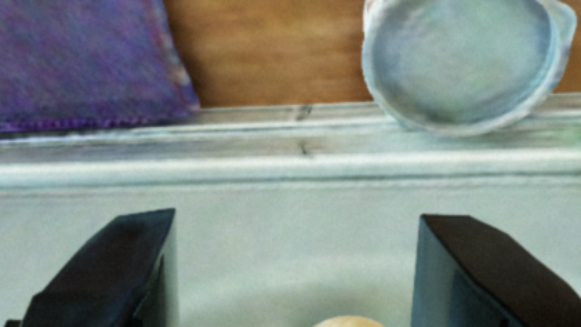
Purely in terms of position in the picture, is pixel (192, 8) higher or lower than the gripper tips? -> higher
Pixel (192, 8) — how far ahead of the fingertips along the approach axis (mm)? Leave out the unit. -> 151
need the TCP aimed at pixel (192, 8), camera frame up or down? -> up
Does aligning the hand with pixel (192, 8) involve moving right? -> nope
